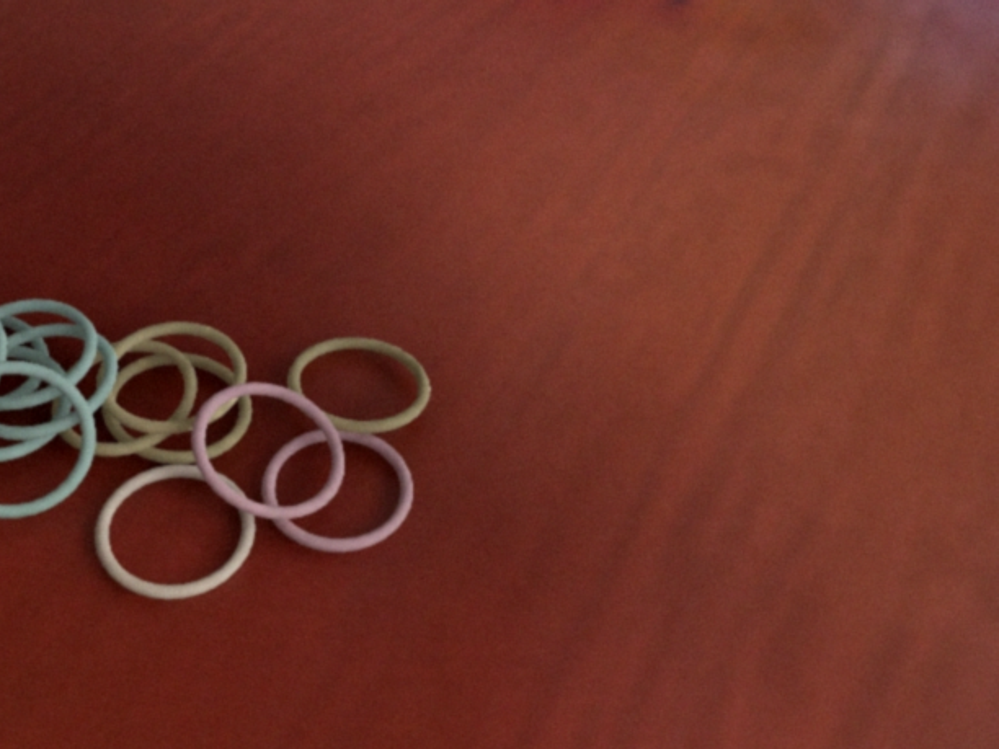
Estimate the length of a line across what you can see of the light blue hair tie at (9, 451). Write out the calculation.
True size ≈ 2.0 cm
Edge pixels: (9, 361), (9, 518)
Size in pixels = 518 − 361 = 157 px
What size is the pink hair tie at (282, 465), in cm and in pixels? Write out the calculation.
True size ≈ 2.1 cm
Edge pixels: (212, 395), (322, 505)
Size in pixels = √((322 − 212)² + (505 − 395)²) = 156 px
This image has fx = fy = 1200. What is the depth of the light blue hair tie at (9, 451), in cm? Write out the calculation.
Depth = focal length × true size / size in pixels = 1200 × 2.0 / 157 = 15.3 cm
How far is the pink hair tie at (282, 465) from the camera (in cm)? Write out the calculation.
Depth = focal length × true size / size in pixels = 1200 × 2.1 / 156 = 16.2 cm
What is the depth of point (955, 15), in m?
0.274
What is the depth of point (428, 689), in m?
0.143
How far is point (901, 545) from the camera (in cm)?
16.5
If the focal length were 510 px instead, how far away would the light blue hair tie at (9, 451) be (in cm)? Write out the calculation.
Depth = focal length × true size / size in pixels = 510 × 2.0 / 157 = 6.5 cm
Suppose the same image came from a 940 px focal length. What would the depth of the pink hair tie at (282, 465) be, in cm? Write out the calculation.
Depth = focal length × true size / size in pixels = 940 × 2.1 / 156 = 12.7 cm
